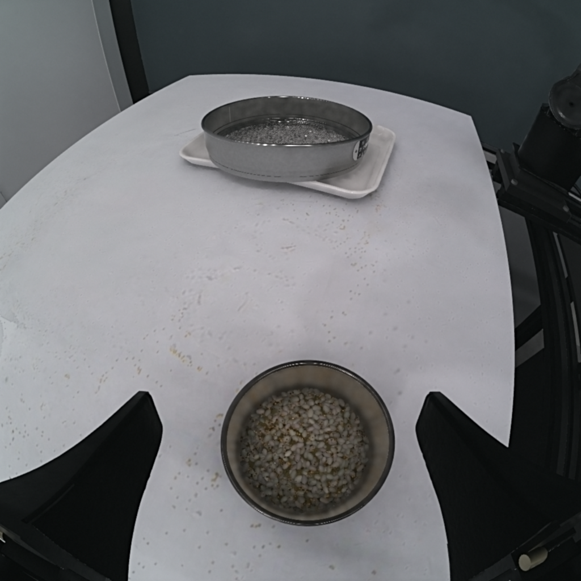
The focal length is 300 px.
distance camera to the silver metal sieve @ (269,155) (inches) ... 10.3
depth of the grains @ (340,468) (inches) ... 5.2
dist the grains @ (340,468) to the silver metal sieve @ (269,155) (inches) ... 10.1
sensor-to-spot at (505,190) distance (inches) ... 12.7
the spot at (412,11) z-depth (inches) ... 17.6
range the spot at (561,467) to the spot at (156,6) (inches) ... 54.4
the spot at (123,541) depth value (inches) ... 2.4
